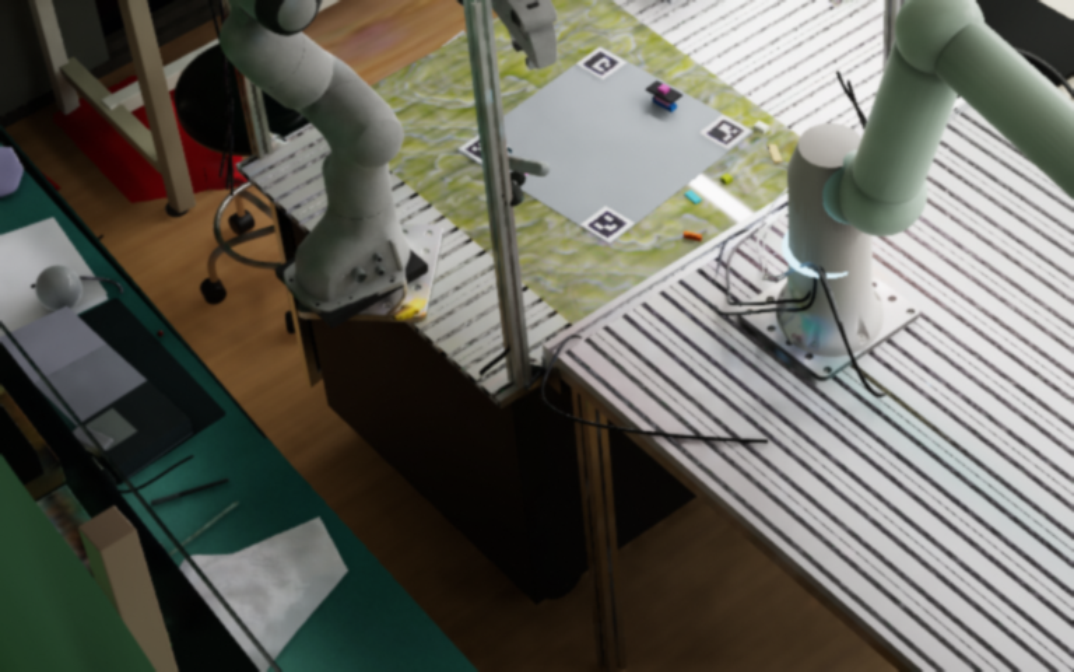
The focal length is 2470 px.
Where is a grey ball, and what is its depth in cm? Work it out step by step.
Location: (65, 289)
Opposite edges: (35, 287), (82, 287)
Size in the image = 82 - 35 = 47 px
Physical size ≈ 8.0 cm
Distance from the camera = focal length * physical size / size in the image = 2470 * 8.0 / 47 = 420.4 cm
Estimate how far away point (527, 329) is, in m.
4.18
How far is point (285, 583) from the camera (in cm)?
381.7
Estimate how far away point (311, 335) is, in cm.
492.6
